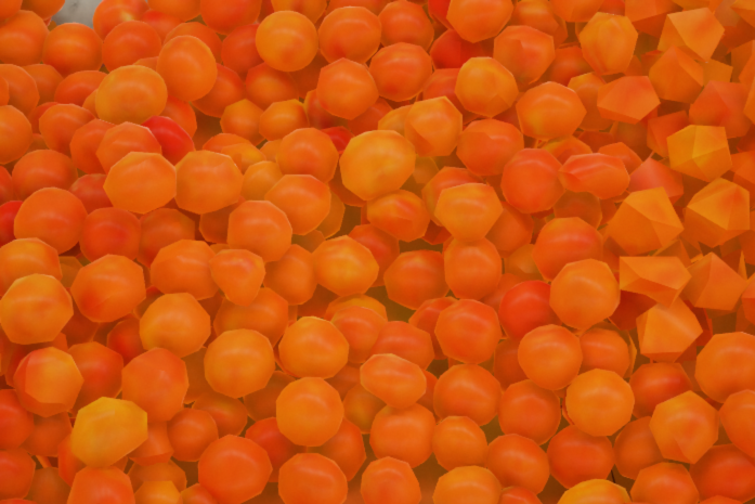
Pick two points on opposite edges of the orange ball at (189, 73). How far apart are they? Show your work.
True size ≈ 3.0 cm
Edges: (172, 39), (201, 97)
Size in the image = √((201 - 172)² + (97 - 39)²) = 65 px
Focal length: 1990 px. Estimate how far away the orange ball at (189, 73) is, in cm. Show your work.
Distance = focal length × true size / size in the image = 1990 × 3.0 / 65 = 91.8 cm
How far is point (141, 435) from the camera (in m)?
0.810
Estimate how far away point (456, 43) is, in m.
0.939
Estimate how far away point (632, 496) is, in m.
0.830
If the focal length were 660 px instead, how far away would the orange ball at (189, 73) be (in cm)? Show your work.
Distance = focal length × true size / size in the image = 660 × 3.0 / 65 = 30.5 cm
